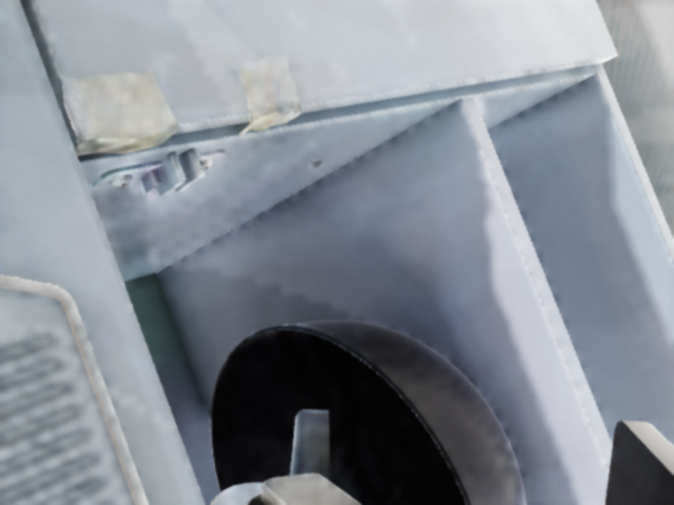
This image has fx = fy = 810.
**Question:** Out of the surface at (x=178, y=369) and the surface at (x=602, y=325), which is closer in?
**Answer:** surface at (x=602, y=325)

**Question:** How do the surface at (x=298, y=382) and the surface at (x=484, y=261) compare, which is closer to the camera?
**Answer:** surface at (x=484, y=261)

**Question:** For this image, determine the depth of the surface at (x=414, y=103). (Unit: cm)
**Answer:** 31.3

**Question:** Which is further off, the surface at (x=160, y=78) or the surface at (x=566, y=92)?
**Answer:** surface at (x=566, y=92)

